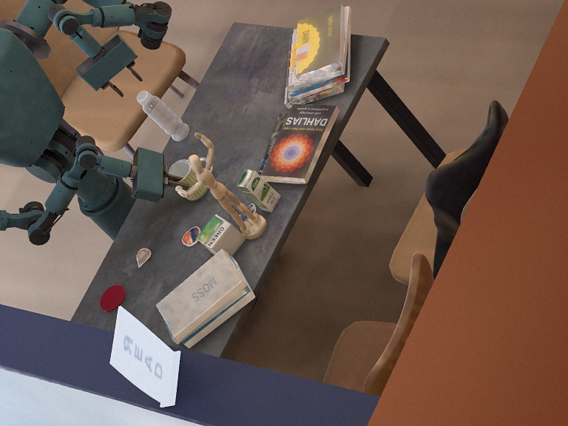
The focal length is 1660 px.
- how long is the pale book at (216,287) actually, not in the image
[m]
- It comes to about 0.24 m.
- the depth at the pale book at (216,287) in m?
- That's 4.29 m.
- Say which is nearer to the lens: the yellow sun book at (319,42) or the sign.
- The sign, by the look of it.
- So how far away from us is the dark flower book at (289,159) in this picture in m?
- About 4.45 m.
